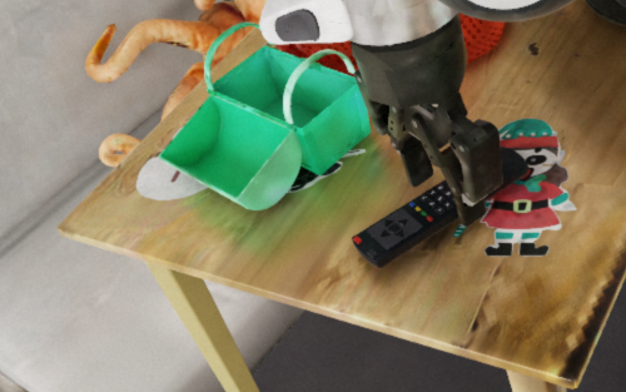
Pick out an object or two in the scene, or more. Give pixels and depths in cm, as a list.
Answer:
- black remote control (431,208): 67.5 cm
- green box (243,143): 81.1 cm

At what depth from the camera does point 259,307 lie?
1450 millimetres

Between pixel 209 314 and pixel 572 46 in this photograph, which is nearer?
pixel 572 46

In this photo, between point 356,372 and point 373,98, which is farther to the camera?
point 356,372

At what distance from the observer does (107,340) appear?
4.734 ft

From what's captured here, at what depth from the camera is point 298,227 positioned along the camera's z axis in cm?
73.0

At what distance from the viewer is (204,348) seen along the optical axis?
3.106 ft

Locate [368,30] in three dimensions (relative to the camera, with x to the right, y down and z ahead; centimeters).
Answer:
(3.4, -10.1, 53.1)

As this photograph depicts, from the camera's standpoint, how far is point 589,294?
593 mm

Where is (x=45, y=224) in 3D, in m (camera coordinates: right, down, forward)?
(-0.521, 0.057, 1.721)

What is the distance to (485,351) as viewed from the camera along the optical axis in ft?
1.913

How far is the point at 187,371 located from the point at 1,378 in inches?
13.11

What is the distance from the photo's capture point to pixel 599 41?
0.807 m

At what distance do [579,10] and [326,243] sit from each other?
1.214 ft

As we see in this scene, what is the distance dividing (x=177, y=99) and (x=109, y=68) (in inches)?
5.35

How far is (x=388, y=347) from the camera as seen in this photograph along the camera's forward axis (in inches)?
50.01

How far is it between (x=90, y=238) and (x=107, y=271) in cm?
79.8

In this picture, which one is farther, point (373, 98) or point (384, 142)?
point (384, 142)
